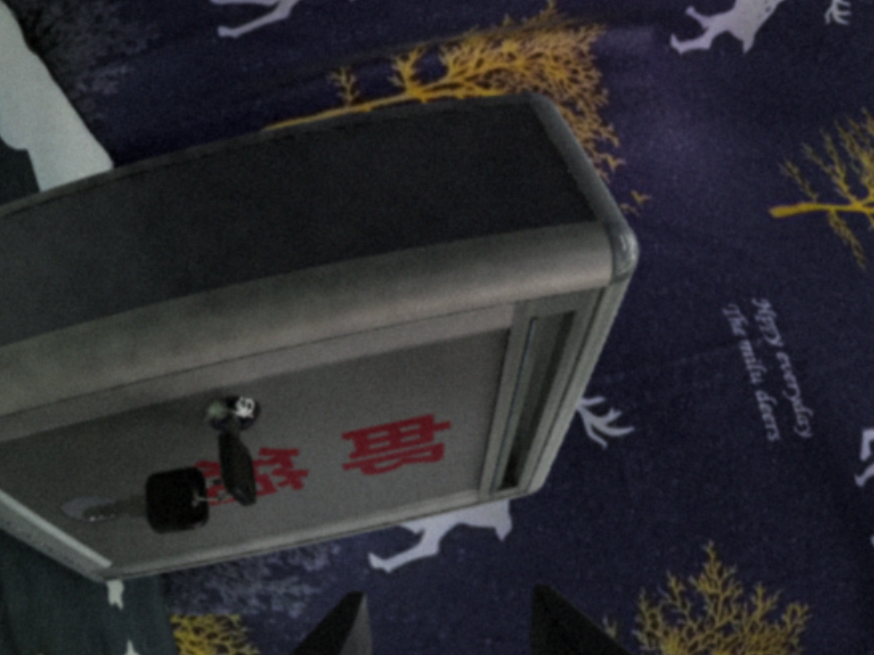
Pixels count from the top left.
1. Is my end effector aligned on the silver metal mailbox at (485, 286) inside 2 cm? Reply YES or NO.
NO
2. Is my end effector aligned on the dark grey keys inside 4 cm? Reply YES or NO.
NO
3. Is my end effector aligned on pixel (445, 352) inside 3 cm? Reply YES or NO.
YES
